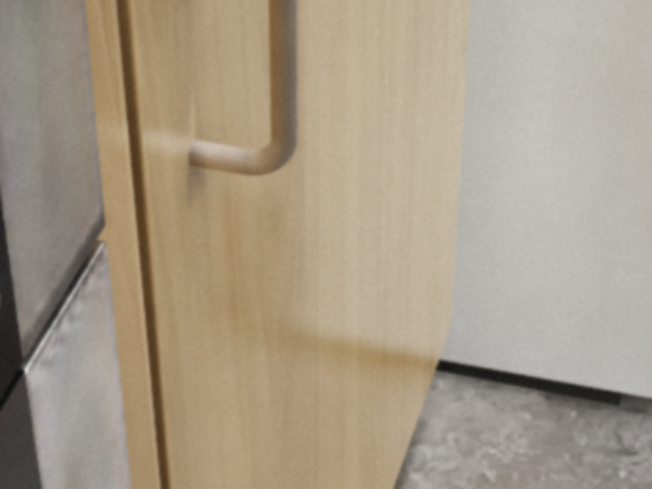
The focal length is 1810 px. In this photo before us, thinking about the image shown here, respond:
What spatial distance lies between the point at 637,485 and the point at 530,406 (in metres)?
0.10

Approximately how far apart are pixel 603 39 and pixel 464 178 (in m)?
0.14

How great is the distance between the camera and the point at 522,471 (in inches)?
46.58

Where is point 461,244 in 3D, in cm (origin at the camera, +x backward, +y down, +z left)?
(-117.3, 0.0, -8.8)

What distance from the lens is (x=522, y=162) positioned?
44.05 inches

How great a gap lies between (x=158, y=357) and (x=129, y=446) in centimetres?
2.8

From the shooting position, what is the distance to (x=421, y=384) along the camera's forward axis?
1.04 meters

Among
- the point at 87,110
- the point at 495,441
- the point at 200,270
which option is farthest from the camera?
the point at 495,441

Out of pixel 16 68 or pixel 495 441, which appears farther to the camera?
pixel 495 441

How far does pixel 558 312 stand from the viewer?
118.6 cm

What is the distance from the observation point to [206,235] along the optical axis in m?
0.57

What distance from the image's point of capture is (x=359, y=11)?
71.6 cm

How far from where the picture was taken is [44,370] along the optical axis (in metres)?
0.37

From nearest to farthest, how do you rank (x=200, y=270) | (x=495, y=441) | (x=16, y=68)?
(x=16, y=68)
(x=200, y=270)
(x=495, y=441)

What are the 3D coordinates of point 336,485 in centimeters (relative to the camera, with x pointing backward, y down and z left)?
(-84.9, 11.3, -0.5)

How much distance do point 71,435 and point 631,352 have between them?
834 mm

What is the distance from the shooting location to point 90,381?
403 millimetres

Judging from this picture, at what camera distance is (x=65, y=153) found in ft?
1.19

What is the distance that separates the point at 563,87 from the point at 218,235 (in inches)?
21.01

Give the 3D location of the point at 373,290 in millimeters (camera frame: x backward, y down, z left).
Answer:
(-850, 22, -22)

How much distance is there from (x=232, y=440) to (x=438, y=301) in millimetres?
417

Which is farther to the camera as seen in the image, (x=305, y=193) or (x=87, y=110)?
(x=305, y=193)
